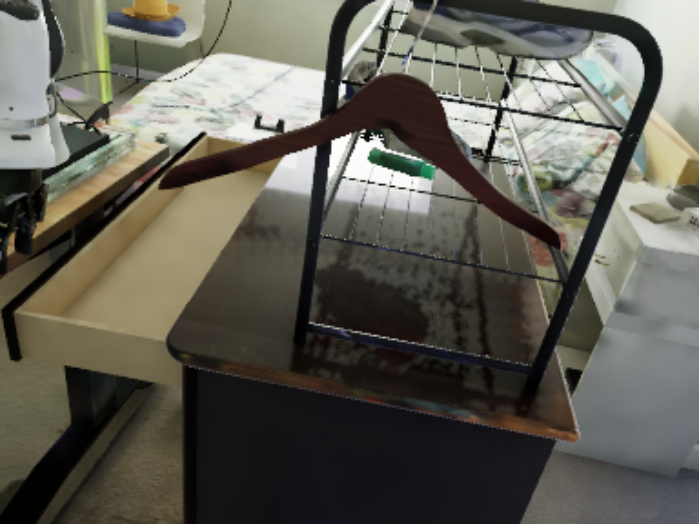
Relative to the camera, the wooden hanger located at (401, 115) sits at a depth of 0.569m.
Point (275, 408) sits 0.748m from the camera.
Seen from the camera, point (539, 199) lies at a depth of 0.844m.
When the black shoe rack located at (647, 95) and point (253, 184) are compared by camera distance, the farther is point (253, 184).
